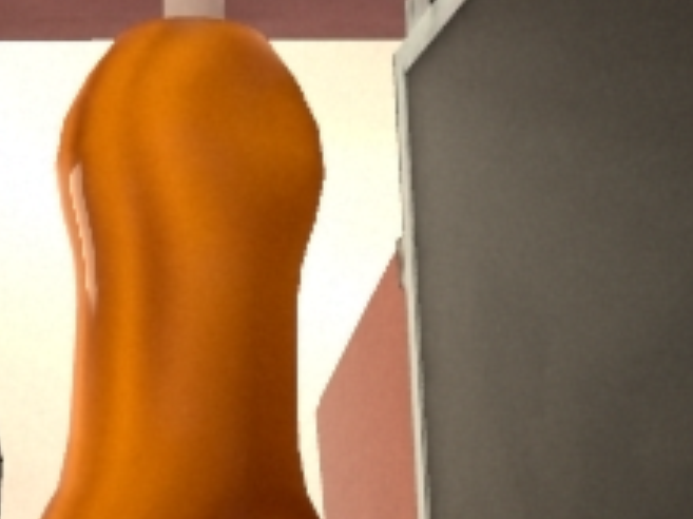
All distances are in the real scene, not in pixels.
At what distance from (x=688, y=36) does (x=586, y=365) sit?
7.6 cm

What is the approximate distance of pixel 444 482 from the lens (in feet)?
1.46

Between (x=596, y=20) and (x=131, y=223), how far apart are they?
0.25m

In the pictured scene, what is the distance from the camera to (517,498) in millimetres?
386

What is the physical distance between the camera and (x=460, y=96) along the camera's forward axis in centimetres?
42.8

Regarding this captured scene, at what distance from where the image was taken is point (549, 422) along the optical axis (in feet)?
1.20

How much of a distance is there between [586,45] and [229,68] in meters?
0.24

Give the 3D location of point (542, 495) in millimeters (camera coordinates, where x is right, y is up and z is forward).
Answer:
(41, -50, 369)

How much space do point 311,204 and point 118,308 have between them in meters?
0.01

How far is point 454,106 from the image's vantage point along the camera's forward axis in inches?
17.07

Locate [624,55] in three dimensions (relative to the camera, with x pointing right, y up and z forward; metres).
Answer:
(0.051, 0.038, 0.323)

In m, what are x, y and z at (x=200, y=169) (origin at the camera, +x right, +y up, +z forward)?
(-0.009, 0.005, 0.103)

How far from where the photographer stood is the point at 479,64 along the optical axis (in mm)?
412

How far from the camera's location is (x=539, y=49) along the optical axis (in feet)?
1.21

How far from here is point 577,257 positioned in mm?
348

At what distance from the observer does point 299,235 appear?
0.352 feet
